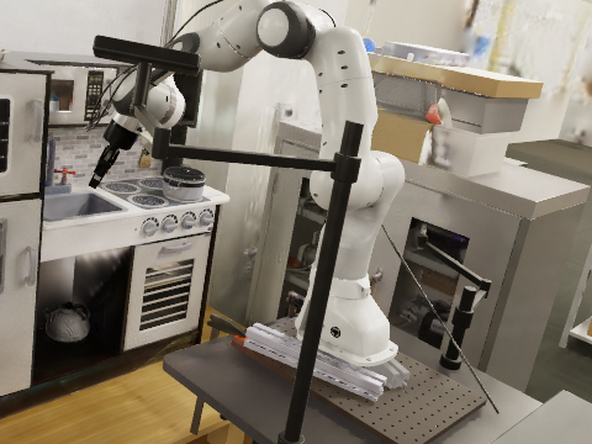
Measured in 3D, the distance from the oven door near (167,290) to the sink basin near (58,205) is 41 centimetres.
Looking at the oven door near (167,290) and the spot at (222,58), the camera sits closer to the spot at (222,58).
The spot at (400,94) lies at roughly 211 centimetres from the camera.
